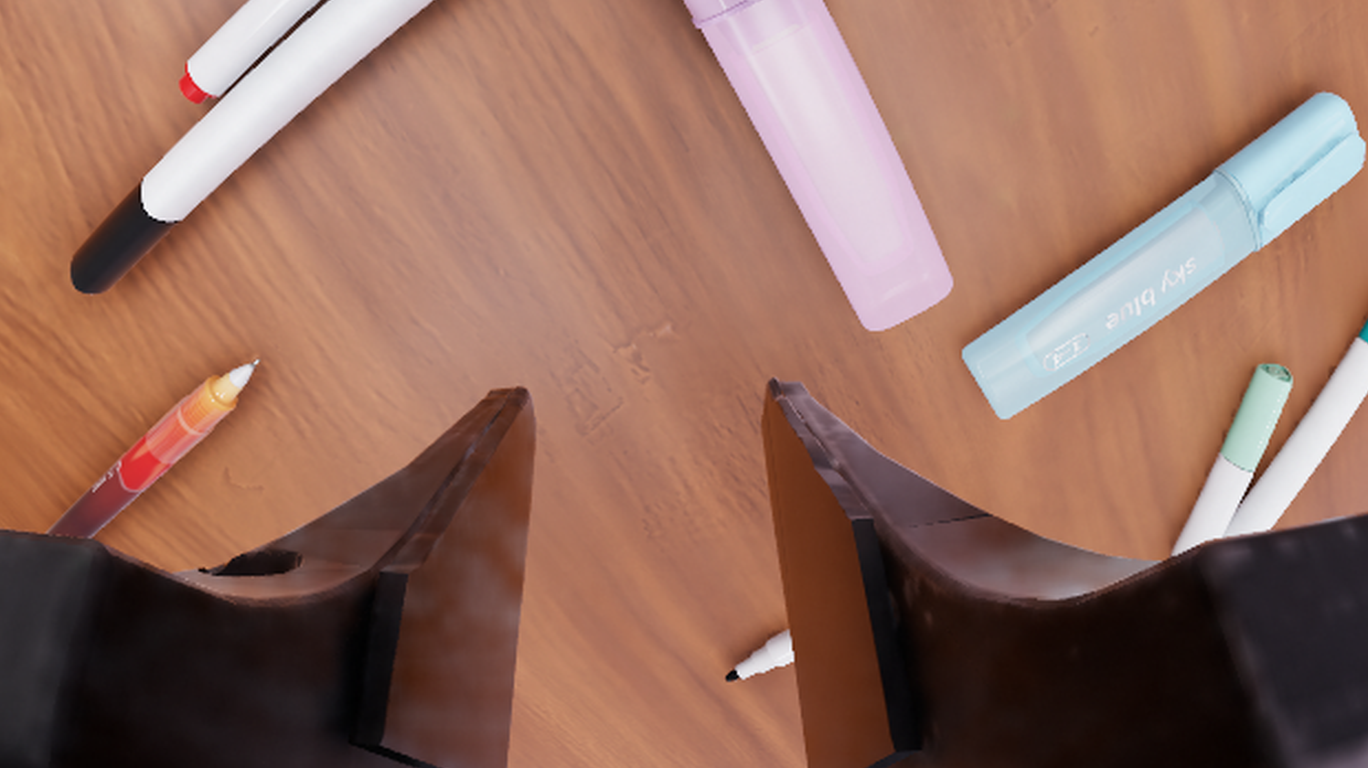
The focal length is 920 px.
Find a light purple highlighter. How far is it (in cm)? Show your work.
Pixel: (890, 285)
Edge pixels: (783, 177), (884, 125)
Size in pixels = sqrt((884 - 783)^2 + (177 - 125)^2) = 114 px
Real size ≈ 2.3 cm
Depth = focal length * real size / size in pixels = 920 * 2.3 / 114 = 18.6 cm
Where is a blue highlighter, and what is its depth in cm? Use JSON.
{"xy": [1221, 208], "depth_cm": 18.7}
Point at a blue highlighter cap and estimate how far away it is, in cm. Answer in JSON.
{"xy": [1272, 177], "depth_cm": 18.2}
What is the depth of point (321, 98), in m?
0.181
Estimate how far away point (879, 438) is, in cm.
22.4
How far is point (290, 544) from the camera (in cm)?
8.0
